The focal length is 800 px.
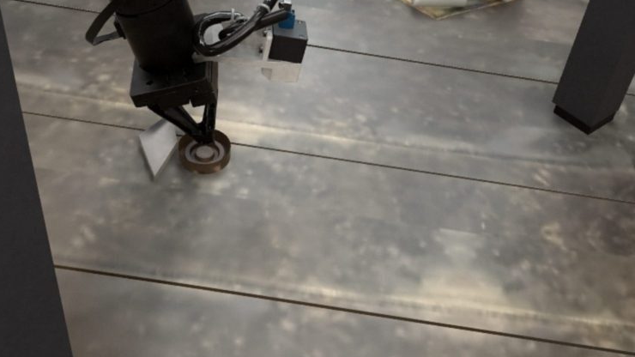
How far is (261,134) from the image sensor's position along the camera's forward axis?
0.78 metres

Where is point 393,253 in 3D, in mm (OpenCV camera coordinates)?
(65, 64, 682)

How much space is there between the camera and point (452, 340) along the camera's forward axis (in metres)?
0.62

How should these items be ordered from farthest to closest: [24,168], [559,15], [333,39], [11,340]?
[559,15]
[333,39]
[11,340]
[24,168]

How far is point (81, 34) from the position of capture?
2.872 ft

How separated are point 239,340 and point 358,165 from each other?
23.0 cm

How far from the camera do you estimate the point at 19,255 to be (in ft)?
1.26

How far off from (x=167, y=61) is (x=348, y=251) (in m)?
0.22

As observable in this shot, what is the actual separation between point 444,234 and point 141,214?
0.27 meters

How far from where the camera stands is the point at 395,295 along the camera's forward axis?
64.9cm

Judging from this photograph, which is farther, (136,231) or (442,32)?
(442,32)

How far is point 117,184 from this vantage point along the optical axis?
2.338ft

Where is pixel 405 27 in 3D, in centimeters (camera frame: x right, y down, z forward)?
(10.5, -17.9, 94.7)

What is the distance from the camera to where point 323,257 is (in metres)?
0.67

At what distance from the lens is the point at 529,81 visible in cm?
89.0

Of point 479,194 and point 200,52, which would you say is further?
point 479,194

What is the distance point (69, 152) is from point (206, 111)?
13.9cm

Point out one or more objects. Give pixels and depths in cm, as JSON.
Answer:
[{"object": "grey flat plate", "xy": [157, 142], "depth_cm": 74.9}]
